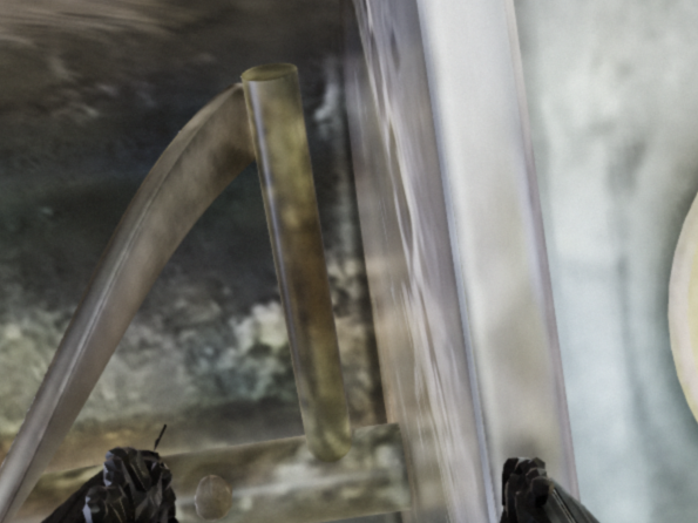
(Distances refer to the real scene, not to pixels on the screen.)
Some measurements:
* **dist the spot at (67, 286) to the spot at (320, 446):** 23 centimeters
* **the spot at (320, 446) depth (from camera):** 37 centimeters
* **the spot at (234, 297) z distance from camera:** 55 centimeters
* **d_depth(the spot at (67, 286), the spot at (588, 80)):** 35 centimeters
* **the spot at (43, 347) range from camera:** 55 centimeters
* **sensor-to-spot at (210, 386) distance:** 56 centimeters
